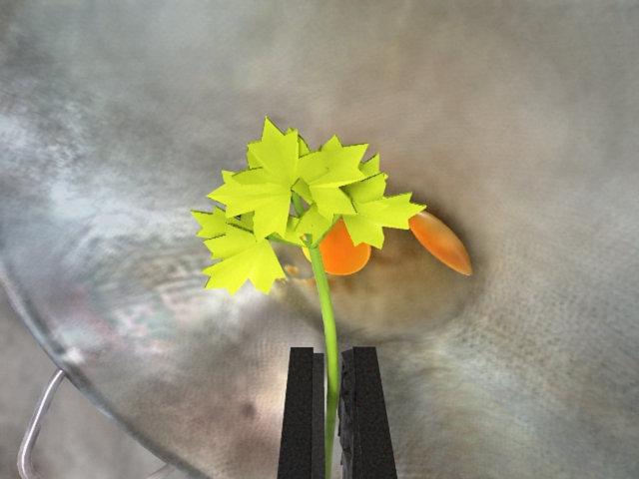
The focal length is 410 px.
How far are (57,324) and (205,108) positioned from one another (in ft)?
0.368

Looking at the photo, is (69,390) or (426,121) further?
(69,390)

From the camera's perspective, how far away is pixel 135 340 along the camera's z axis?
0.592ft

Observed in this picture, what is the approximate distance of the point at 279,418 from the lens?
0.661 ft

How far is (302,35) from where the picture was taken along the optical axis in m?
0.095

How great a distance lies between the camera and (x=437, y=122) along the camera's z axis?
0.112 metres

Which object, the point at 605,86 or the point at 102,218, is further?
the point at 102,218

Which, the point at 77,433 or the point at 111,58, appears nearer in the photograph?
the point at 111,58

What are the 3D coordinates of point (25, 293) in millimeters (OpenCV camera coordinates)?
(-110, 20, 152)

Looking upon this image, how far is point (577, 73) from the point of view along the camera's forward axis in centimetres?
8.1

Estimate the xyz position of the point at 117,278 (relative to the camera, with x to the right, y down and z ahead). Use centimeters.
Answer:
(-8.2, 1.6, 16.4)

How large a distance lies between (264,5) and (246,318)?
0.450 feet

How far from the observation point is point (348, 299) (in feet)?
0.600

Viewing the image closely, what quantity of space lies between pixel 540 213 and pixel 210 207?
0.113m

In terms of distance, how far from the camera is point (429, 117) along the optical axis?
0.111 meters

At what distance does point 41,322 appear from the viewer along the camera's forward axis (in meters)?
0.161

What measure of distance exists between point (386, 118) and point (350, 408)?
0.079m
